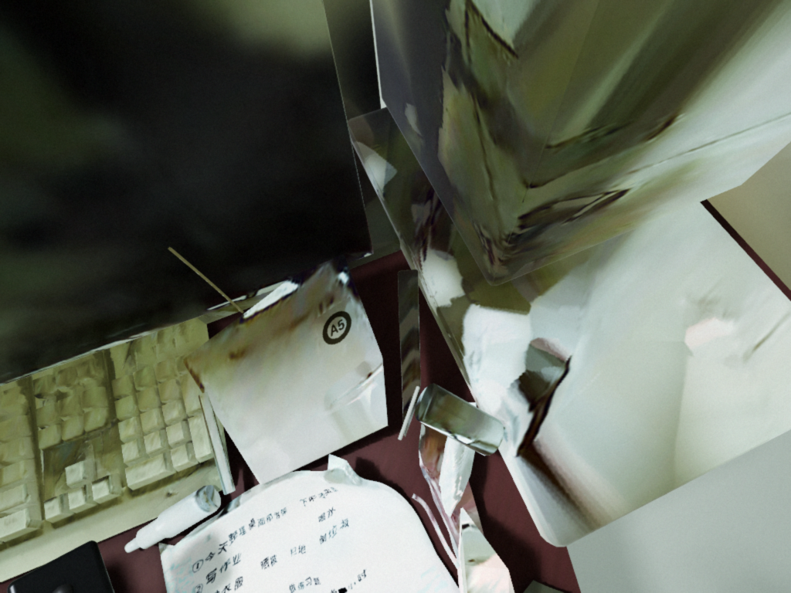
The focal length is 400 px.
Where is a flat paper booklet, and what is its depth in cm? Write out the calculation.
Pixel: (309, 405)
Opposite edges: (214, 411), (373, 335)
Size in the image = √((373 - 214)² + (411 - 335)²) = 176 px
Physical size ≈ 15.3 cm
Depth = focal length · physical size / size in the image = 400 · 15.3 / 176 = 34.8 cm
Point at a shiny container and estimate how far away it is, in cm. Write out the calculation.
Pixel: (480, 433)
Opposite edges: (450, 437), (469, 403)
Size in the image = √((469 - 450)² + (437 - 403)²) = 39 px
Physical size ≈ 2.9 cm
Depth = focal length · physical size / size in the image = 400 · 2.9 / 39 = 29.7 cm
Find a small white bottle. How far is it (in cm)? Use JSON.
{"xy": [170, 519], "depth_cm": 32.3}
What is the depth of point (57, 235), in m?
0.228
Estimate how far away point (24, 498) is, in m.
0.328
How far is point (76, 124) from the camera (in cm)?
18.1
